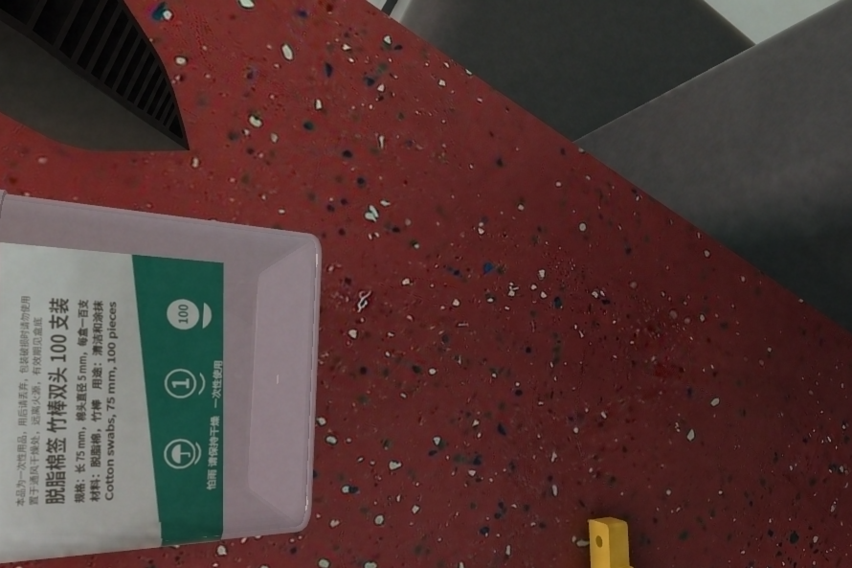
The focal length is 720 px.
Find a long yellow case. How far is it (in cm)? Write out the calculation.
Pixel: (608, 542)
Opposite edges: (590, 566), (628, 564)
Span in pixels = √((628 - 590)² + (566 - 564)²) = 38 px
Physical span ≈ 1.4 cm
Depth = focal length · physical span / span in pixels = 720 · 1.4 / 38 = 26.5 cm
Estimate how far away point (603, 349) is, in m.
0.28
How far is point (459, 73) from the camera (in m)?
0.26
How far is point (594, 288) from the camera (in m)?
0.28
